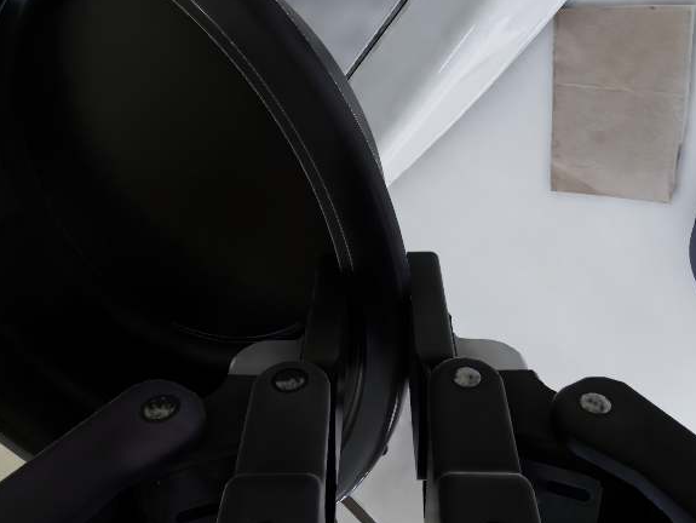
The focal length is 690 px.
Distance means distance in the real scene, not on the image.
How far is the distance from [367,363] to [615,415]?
54 mm

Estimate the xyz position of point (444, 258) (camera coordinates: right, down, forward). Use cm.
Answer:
(10.4, -0.3, 73.7)

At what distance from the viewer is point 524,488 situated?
0.084m

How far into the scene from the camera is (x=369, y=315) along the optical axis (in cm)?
13.3

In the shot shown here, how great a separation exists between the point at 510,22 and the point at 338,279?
0.267 metres

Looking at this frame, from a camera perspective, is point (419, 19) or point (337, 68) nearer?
point (337, 68)

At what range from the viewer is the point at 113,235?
0.227 metres

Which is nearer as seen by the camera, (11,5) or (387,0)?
(11,5)

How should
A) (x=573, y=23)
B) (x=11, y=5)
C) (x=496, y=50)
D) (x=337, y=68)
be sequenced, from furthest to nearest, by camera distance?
(x=573, y=23), (x=496, y=50), (x=11, y=5), (x=337, y=68)

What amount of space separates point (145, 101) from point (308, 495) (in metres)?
0.140

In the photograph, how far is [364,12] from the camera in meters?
0.304

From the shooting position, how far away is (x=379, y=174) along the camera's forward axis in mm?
122

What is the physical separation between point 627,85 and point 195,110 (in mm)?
468

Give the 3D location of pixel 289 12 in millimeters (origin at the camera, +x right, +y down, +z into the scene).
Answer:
(-13, -56, 155)

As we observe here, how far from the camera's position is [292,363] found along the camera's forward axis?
11.2 centimetres

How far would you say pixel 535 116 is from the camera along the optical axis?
1.998 ft

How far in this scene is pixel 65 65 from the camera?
0.199 m

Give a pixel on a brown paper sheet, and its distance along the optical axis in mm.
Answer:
[623,150], 581 mm
